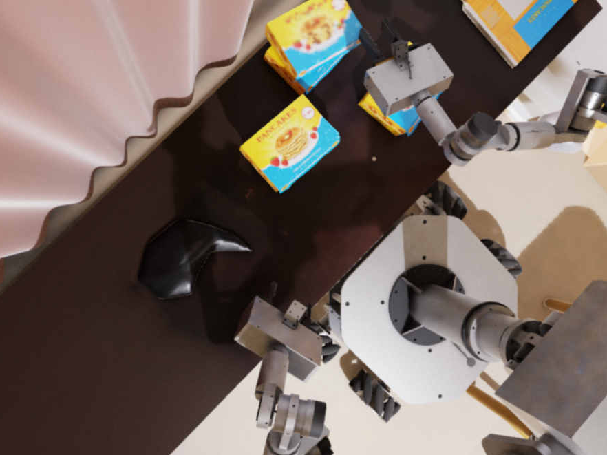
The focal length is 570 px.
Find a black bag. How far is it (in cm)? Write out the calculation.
Position in the image: (185, 257)
Opposite edges: (143, 285), (221, 229)
Size in the image = sqrt((221 - 143)**2 + (285 - 229)**2) = 96 px
Physical size ~ 20.0 cm
Distance = focal length * physical size / size in the image = 570 * 20.0 / 96 = 118.8 cm
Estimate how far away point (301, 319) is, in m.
1.065
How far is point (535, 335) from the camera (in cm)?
113.9
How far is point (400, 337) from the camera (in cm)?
174.5
